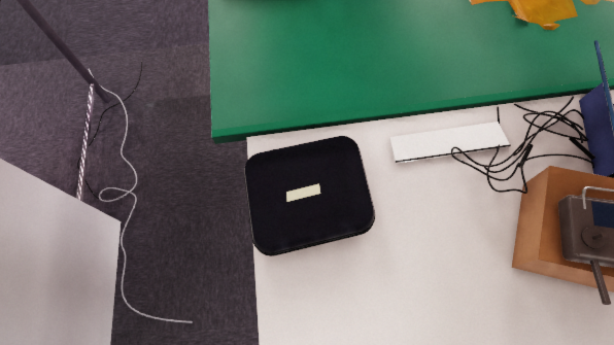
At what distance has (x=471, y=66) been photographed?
3.288 feet

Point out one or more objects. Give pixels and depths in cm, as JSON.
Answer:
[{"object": "remote control", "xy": [608, 242], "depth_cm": 66.6}, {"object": "carton", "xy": [542, 190], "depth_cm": 77.3}, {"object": "flat white box", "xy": [435, 148], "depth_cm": 91.0}, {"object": "tablet", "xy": [604, 123], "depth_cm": 88.5}, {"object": "black case", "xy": [315, 212], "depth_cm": 77.0}]

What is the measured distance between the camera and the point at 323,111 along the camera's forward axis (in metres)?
0.96

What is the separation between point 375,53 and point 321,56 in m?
0.15

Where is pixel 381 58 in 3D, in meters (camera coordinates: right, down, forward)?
(0.206, -0.317, 1.026)

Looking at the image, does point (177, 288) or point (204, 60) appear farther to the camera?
point (204, 60)

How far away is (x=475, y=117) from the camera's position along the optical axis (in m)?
0.95

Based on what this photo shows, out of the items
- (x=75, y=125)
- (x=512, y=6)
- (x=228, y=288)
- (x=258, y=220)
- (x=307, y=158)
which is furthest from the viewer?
(x=75, y=125)

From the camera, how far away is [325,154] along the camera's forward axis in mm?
824

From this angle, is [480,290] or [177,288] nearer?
[480,290]

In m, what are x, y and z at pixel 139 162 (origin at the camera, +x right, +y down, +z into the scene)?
(-0.831, -0.050, 1.759)

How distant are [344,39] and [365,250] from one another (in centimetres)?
60.8

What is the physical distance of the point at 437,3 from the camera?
109.7 cm

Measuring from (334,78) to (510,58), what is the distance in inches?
18.82

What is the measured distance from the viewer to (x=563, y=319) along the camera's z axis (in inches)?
29.73

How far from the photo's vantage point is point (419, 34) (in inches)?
41.47

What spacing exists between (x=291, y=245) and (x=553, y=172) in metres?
0.57

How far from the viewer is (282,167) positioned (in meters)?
0.82
